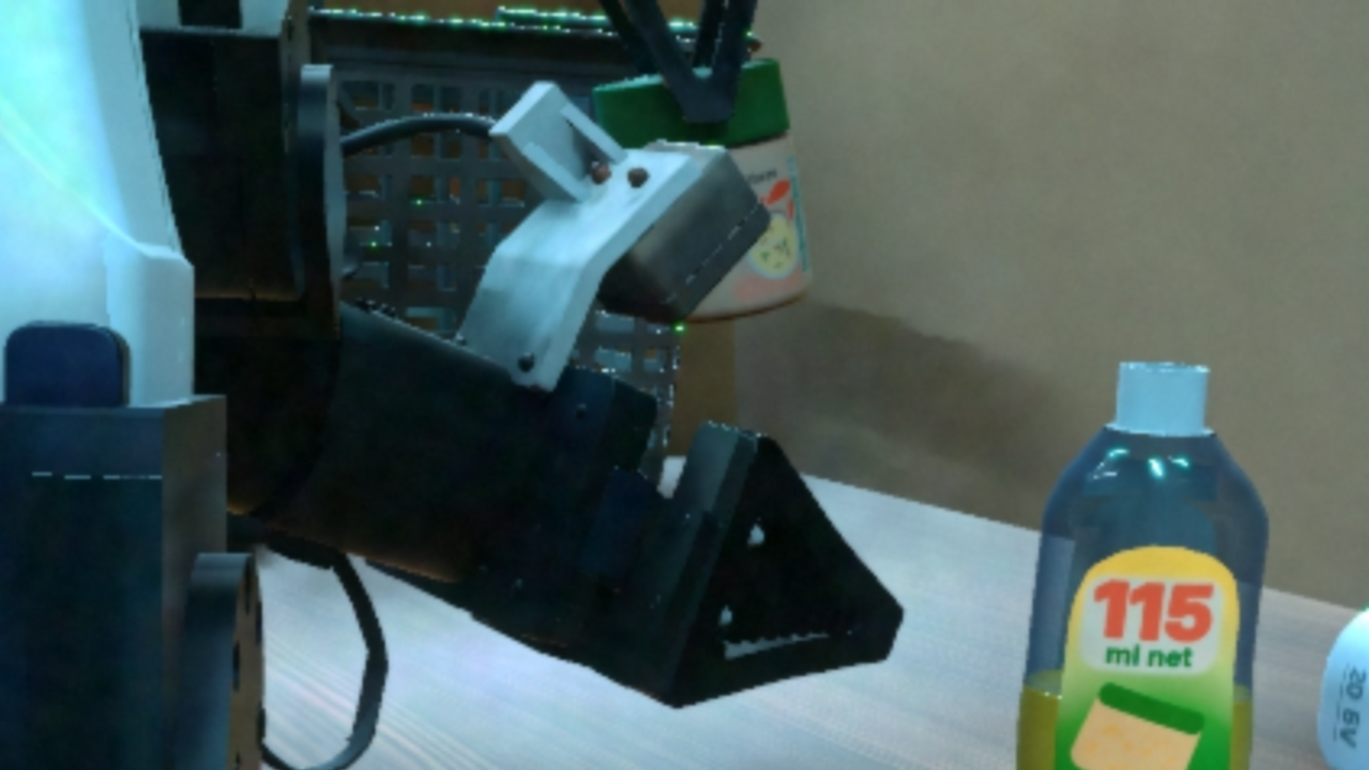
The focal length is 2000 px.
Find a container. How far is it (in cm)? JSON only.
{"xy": [1101, 677], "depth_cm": 52.0}
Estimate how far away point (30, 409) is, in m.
0.207
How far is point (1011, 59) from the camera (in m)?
1.202
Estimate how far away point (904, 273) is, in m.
1.305
